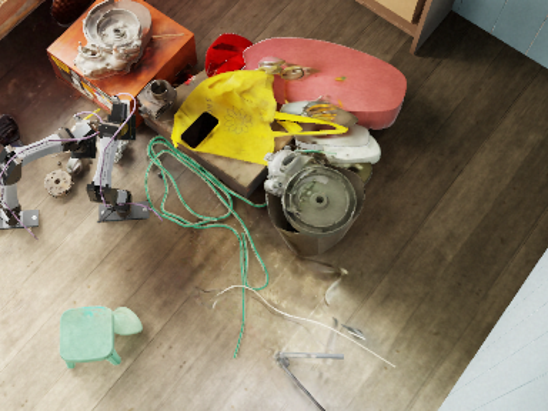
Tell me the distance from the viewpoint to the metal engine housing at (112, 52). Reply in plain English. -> 3.18 meters or so.
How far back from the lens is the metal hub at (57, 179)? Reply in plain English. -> It's about 3.23 meters away.
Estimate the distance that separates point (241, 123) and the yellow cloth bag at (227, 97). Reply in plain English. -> Around 0.12 meters.
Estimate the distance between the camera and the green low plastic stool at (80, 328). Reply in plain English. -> Estimated at 2.89 meters.
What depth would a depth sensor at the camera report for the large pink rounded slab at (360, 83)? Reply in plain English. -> About 3.23 meters.
